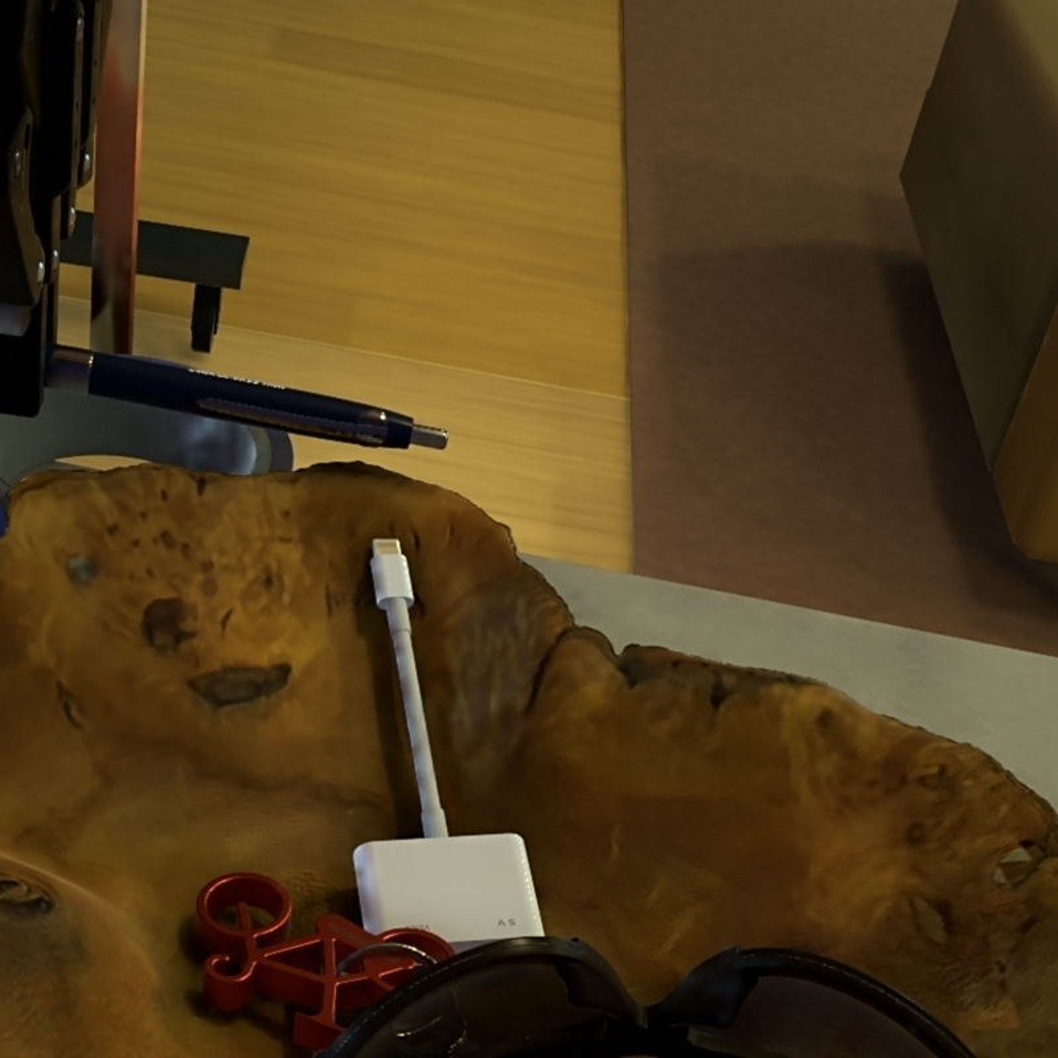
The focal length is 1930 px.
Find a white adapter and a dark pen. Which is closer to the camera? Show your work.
White adapter: pixel (470, 889), depth ≈ 40.7 cm
Dark pen: pixel (160, 385), depth ≈ 47.1 cm
Compare the depths: 40.7 < 47.1
Closer: white adapter
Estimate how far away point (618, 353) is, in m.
2.27
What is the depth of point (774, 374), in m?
2.27
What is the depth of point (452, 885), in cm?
40.7
